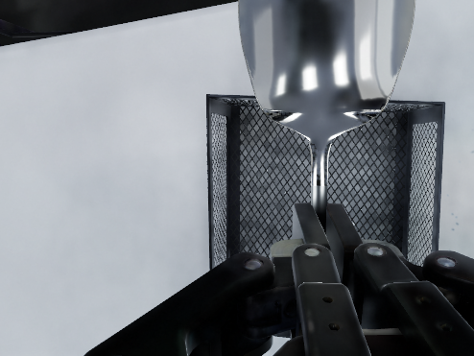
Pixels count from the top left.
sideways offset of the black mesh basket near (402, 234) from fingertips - 6 centimetres to the right
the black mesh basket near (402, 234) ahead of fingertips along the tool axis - 6 centimetres
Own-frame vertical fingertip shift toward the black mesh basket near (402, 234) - down
